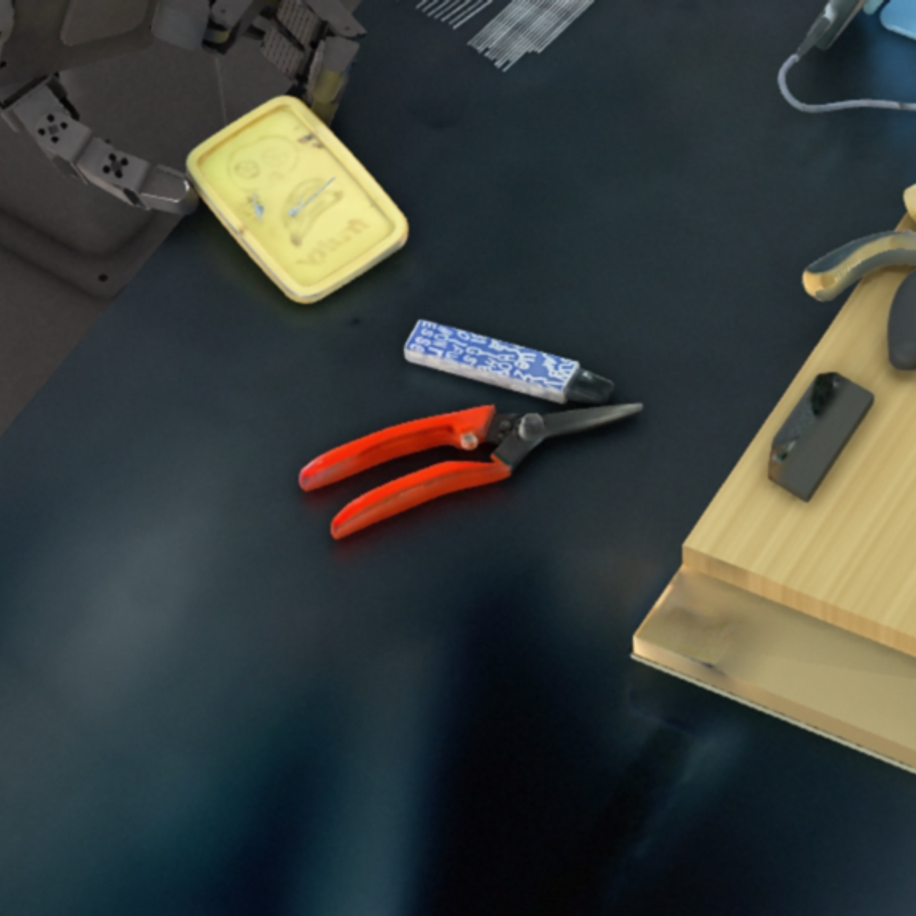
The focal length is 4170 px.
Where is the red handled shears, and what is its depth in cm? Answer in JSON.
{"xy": [509, 433], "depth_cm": 207.2}
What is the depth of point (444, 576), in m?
2.024
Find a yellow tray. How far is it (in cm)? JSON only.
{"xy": [357, 218], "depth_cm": 216.5}
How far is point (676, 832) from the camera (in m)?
1.918
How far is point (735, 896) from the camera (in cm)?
189.3
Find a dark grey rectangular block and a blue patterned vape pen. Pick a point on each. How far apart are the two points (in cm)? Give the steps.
Dark grey rectangular block: at (813, 444), depth ≈ 201.8 cm
Blue patterned vape pen: at (574, 385), depth ≈ 208.5 cm
Offset in the image plane ≈ 11.9 cm
Depth offset = 208.5 - 201.8 = 6.7 cm
Total distance = √(offset in the image plane² + depth offset²) = √(11.9² + 6.7²) = 13.7 cm
